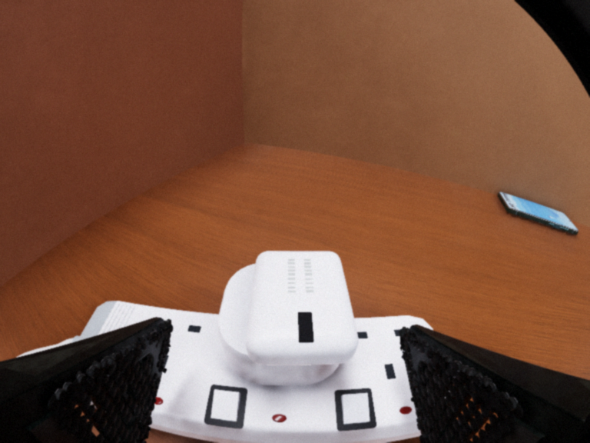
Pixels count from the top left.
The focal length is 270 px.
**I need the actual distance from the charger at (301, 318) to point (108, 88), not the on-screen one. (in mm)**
I get 320 mm.

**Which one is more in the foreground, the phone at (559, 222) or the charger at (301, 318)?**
The charger, it seems.

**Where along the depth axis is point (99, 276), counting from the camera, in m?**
It's 0.189 m away.

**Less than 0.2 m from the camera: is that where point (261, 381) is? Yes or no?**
yes

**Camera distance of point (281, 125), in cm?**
Close to 47.9 cm.

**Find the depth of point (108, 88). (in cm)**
23.3 cm, roughly.

